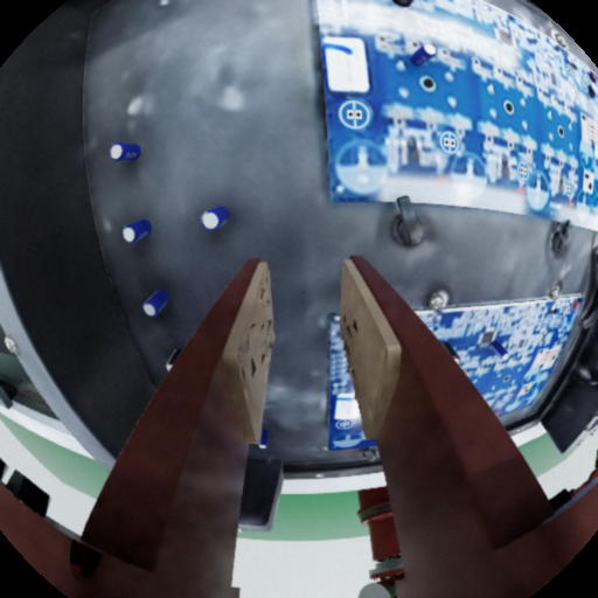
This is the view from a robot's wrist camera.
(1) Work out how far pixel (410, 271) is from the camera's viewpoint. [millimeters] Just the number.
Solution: 88
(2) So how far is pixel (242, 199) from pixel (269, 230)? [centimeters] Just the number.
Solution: 1.4
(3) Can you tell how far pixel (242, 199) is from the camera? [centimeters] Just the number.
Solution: 7.8
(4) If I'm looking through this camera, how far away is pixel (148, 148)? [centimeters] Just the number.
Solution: 6.8
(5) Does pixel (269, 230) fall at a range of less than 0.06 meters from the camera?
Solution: No
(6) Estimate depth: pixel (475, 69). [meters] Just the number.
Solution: 0.051
